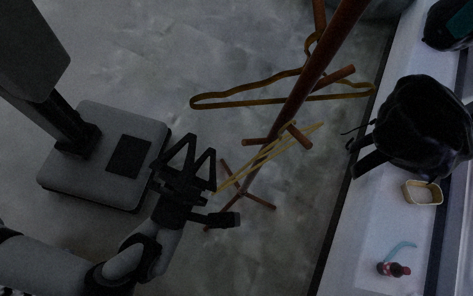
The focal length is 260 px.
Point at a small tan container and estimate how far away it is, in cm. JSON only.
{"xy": [431, 193], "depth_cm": 116.0}
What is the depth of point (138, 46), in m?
1.736
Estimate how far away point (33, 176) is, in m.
1.356
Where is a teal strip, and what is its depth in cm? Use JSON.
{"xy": [392, 252], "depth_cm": 104.3}
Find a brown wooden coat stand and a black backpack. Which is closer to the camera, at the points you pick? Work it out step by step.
Brown wooden coat stand: pixel (345, 16), depth ≈ 33.4 cm
Black backpack: pixel (413, 121), depth ≈ 97.9 cm
Depths: 33.4 < 97.9
Answer: brown wooden coat stand
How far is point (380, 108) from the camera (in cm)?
120.9
